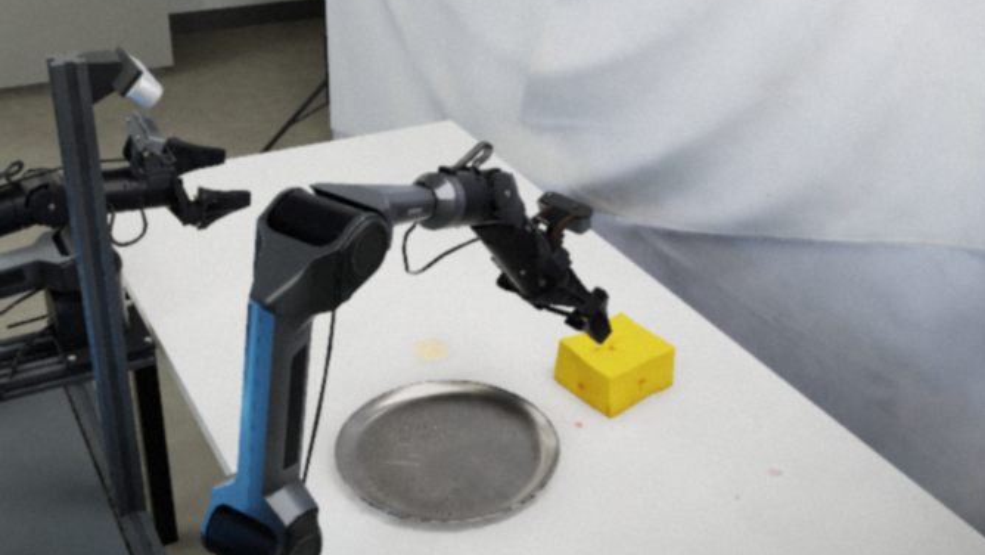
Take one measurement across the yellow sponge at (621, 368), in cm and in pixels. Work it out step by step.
Physical size ≈ 13.1 cm
Edge pixels: (572, 336), (656, 392)
Size in pixels = sqrt((656 - 572)^2 + (392 - 336)^2) = 101 px
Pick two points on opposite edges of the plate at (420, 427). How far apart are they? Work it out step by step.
Physical size ≈ 26.4 cm
Edge pixels: (335, 451), (559, 451)
Size in pixels = 559 - 335 = 224 px
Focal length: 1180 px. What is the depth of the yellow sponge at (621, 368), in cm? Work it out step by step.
Distance = focal length * physical size / size in pixels = 1180 * 13.1 / 101 = 153.0 cm
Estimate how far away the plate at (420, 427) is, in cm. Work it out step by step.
Distance = focal length * physical size / size in pixels = 1180 * 26.4 / 224 = 139.1 cm
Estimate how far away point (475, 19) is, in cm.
269.1
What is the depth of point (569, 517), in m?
1.318
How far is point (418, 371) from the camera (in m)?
1.552
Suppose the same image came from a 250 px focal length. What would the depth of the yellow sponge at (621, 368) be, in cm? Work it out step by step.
Distance = focal length * physical size / size in pixels = 250 * 13.1 / 101 = 32.4 cm
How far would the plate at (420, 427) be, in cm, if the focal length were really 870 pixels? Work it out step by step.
Distance = focal length * physical size / size in pixels = 870 * 26.4 / 224 = 102.5 cm
